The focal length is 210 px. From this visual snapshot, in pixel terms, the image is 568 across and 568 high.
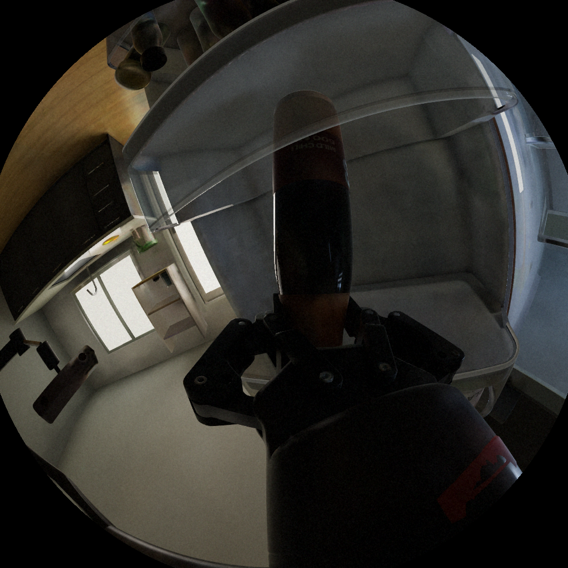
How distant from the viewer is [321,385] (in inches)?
2.65

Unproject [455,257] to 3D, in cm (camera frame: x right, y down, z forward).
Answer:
(24.8, -3.9, 23.0)

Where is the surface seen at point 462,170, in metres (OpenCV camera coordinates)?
(0.219, -0.140, 0.163)

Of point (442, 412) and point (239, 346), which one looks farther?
point (239, 346)

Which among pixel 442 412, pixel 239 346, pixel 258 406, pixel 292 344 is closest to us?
pixel 442 412

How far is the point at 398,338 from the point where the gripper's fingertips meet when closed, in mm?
77

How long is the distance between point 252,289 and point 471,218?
34.3 centimetres

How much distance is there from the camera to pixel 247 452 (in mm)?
934

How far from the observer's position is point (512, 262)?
0.145 metres

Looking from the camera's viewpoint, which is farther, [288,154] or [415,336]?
[288,154]

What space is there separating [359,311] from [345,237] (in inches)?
1.97

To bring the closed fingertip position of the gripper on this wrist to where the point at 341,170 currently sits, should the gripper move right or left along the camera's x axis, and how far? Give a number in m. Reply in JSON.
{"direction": "right", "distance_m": 0.020}

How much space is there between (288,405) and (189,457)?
1547 mm

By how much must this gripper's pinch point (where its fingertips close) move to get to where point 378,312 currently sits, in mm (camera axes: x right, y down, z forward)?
(100, 21, 75)

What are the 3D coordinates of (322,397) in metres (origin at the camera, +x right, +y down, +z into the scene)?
(0.014, 0.041, 0.068)

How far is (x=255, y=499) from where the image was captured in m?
0.640

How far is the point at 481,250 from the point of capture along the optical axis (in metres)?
0.176

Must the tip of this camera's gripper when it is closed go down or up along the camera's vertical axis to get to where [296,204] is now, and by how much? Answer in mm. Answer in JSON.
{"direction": "up", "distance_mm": 66}

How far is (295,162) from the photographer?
0.125 m

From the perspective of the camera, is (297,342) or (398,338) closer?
(297,342)

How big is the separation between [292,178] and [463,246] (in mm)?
265

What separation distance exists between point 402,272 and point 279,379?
0.924 feet

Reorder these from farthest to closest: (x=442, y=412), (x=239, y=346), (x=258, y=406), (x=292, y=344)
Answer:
(x=239, y=346) → (x=292, y=344) → (x=258, y=406) → (x=442, y=412)

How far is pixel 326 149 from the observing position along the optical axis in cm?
12.3

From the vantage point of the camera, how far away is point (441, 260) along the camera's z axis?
24.5 cm

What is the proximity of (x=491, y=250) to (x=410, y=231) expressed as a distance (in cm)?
12.1

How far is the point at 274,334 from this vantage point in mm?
106
